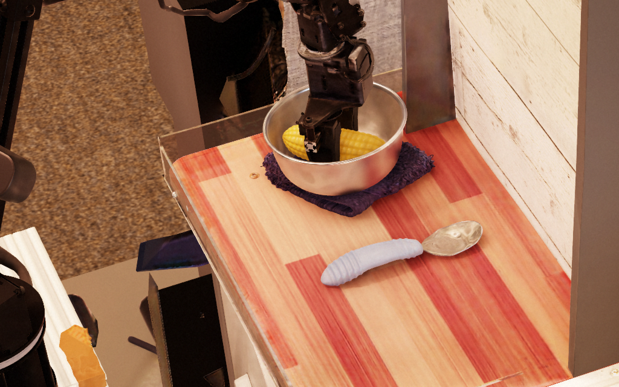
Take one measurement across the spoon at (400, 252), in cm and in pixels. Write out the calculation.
Physical size ≈ 13.3 cm
Edges: (322, 273), (482, 231)
Apparent size = sqrt((482 - 322)^2 + (273 - 231)^2) = 165 px
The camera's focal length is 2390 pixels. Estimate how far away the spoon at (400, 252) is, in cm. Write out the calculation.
Distance = focal length * physical size / apparent size = 2390 * 13.3 / 165 = 192.6 cm
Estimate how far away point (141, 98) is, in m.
2.988
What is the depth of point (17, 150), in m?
2.930
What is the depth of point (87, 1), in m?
3.169
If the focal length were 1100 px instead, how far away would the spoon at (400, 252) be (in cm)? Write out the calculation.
Distance = focal length * physical size / apparent size = 1100 * 13.3 / 165 = 88.7 cm
